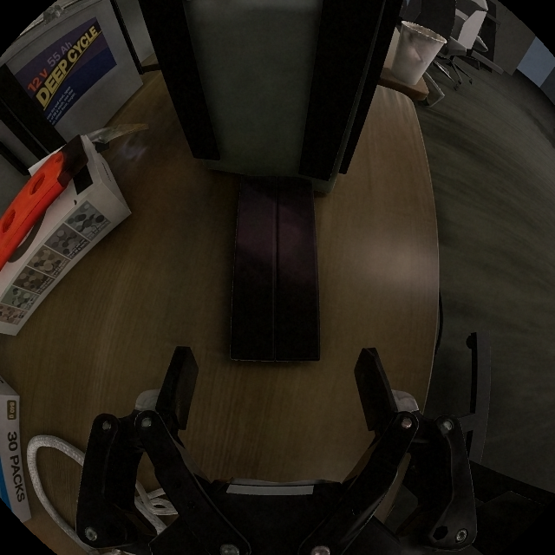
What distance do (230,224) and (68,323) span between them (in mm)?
197

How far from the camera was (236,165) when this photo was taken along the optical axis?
210mm

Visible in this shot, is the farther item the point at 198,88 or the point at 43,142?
the point at 43,142

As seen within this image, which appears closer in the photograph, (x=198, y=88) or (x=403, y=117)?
(x=198, y=88)

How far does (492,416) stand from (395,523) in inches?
24.19

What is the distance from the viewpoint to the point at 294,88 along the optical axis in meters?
0.120

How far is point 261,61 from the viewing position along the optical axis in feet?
0.344

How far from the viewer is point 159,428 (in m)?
0.072

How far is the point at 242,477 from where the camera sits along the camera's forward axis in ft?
0.489

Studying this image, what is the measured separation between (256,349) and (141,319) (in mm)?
105

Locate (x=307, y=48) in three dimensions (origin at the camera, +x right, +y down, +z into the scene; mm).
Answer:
(16, -125, 91)

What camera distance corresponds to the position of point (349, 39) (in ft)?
0.248

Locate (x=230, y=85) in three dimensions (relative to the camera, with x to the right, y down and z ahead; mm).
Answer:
(-32, -129, 126)

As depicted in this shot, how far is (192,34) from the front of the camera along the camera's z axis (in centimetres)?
8.8

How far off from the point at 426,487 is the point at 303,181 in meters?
0.227

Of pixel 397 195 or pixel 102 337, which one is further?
pixel 397 195

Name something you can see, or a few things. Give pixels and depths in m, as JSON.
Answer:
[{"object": "white paper cup", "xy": [420, 42], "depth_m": 0.204}, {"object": "dark block", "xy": [288, 230], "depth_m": 0.190}, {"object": "white rope", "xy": [80, 458], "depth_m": 0.130}]

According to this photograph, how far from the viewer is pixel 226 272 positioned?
197 millimetres
